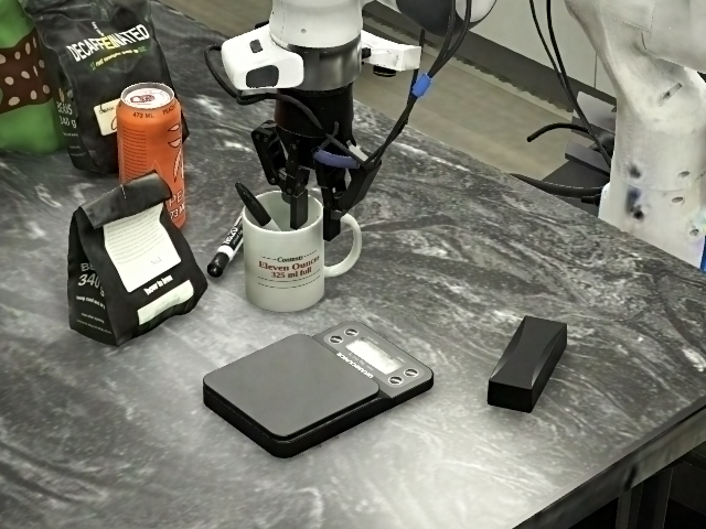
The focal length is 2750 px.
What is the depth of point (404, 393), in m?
2.610
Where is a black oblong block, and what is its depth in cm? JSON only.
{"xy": [510, 392], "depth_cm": 259.9}
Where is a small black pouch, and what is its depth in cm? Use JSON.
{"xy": [109, 260], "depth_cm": 268.3}
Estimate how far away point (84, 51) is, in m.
2.933
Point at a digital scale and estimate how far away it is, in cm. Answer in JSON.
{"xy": [310, 391], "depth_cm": 258.6}
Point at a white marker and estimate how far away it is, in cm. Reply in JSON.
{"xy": [236, 241], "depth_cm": 283.5}
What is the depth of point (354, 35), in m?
2.571
